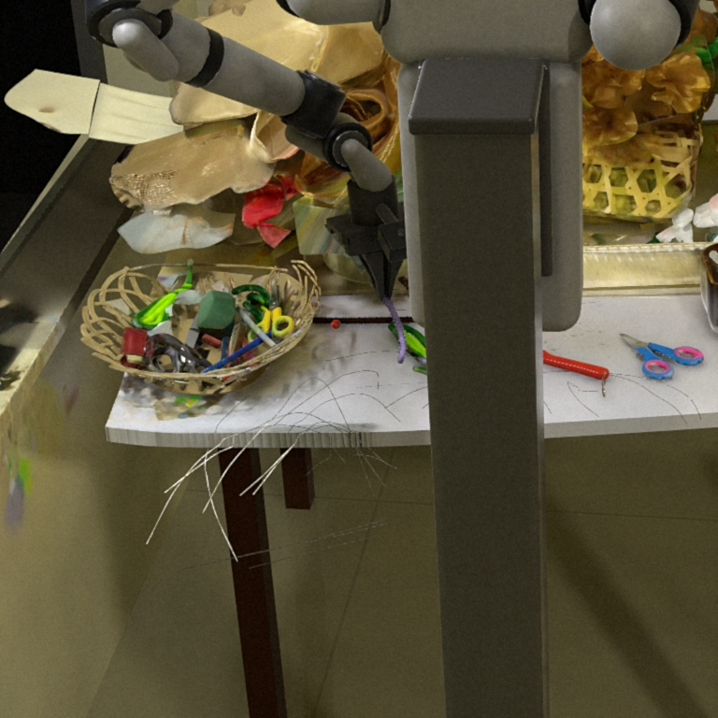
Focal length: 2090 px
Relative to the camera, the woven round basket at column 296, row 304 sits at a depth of 2.52 metres.
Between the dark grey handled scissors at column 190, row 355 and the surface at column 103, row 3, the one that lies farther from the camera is the dark grey handled scissors at column 190, row 355.
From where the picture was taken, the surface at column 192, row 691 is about 3.04 metres away.
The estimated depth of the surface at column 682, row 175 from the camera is 2.67 metres.
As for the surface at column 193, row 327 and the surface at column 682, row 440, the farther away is the surface at column 682, row 440.
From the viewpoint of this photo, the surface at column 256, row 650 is 2.73 metres away.
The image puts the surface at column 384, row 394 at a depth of 2.41 metres.
